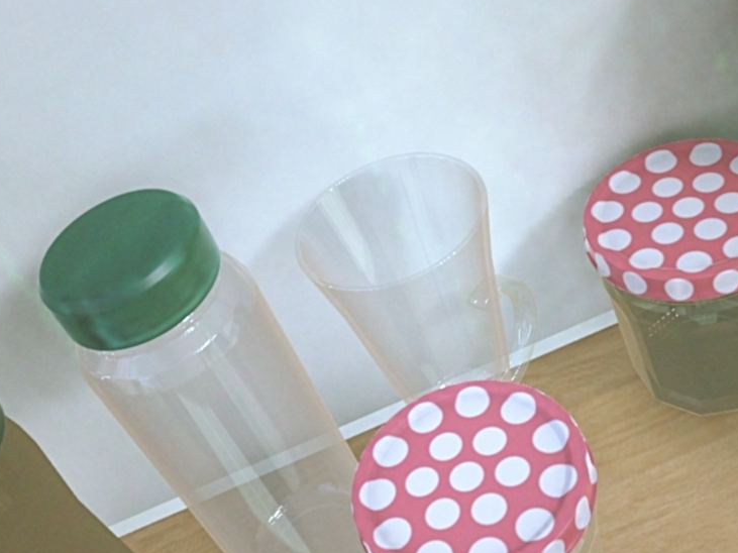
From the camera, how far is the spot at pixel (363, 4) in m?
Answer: about 0.37 m
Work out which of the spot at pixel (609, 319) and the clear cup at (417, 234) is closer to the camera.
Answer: the clear cup at (417, 234)
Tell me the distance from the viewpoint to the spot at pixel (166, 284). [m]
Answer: about 0.32 m
